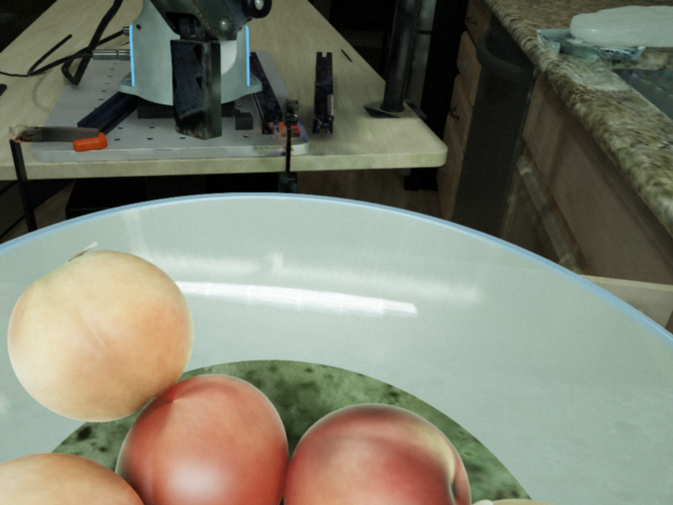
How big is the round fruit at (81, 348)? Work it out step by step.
Physical size ≈ 6.4 cm
Endpoints: (24, 387), (177, 285)
Apparent size = √((177 − 24)² + (387 − 285)²) = 184 px
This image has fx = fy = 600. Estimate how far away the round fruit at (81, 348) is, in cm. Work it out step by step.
Depth = focal length × physical size / apparent size = 600 × 6.4 / 184 = 20.9 cm
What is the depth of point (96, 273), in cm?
21.4
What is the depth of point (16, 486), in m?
0.157
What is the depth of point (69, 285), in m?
0.210
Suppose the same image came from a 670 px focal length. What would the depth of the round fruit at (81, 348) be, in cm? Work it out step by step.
Depth = focal length × physical size / apparent size = 670 × 6.4 / 184 = 23.3 cm
